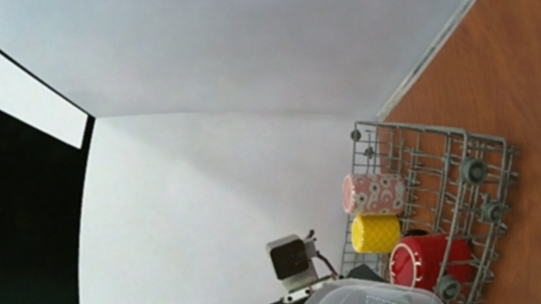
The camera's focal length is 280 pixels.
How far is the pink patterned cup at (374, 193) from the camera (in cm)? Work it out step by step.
True span: about 8.2 cm
Edges: (374, 173), (374, 214)
Apparent span = 214 - 173 = 41 px
Depth = focal length * true span / apparent span = 280 * 8.2 / 41 = 56.0 cm
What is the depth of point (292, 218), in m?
0.772
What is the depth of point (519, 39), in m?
0.199
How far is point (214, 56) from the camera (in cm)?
55.0
